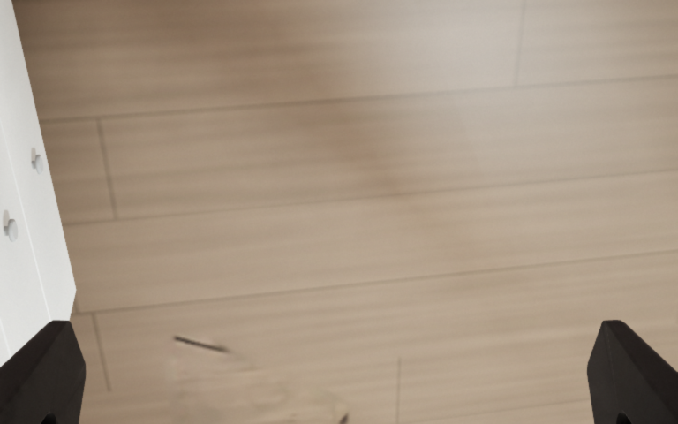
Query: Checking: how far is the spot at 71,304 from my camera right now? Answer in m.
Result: 1.230 m
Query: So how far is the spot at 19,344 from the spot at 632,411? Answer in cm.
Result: 93.4 cm
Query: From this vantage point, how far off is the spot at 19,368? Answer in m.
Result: 0.112 m
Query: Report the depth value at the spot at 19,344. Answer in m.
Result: 0.932 m
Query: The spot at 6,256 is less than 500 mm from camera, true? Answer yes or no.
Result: no
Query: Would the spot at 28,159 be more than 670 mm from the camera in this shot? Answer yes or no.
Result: yes
